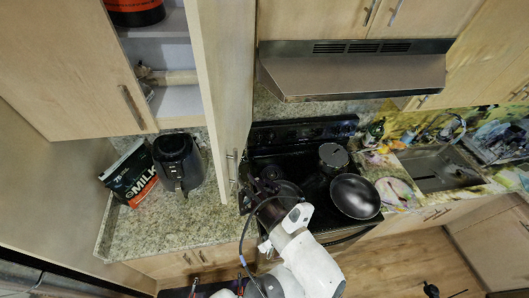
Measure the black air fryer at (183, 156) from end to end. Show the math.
Real size ≈ 27.3 cm
Endpoints: (152, 157), (201, 156)
Apparent size = √((201 − 152)² + (157 − 156)²) = 49 px
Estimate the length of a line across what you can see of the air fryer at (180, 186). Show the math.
Real size ≈ 22.3 cm
Endpoints: (164, 189), (201, 183)
Apparent size = √((201 − 164)² + (189 − 183)²) = 37 px
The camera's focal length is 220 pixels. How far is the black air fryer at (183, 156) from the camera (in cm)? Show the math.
Depth = focal length × real size ÷ apparent size = 220 × 27.3 ÷ 49 = 122.6 cm
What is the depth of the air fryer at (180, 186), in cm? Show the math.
Depth = focal length × real size ÷ apparent size = 220 × 22.3 ÷ 37 = 132.6 cm
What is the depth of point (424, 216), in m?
1.751
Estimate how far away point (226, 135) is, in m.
0.557
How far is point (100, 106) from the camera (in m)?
0.770
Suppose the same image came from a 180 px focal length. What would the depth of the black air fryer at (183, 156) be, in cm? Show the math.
Depth = focal length × real size ÷ apparent size = 180 × 27.3 ÷ 49 = 100.3 cm
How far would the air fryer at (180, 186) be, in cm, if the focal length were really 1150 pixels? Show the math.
Depth = focal length × real size ÷ apparent size = 1150 × 22.3 ÷ 37 = 693.1 cm
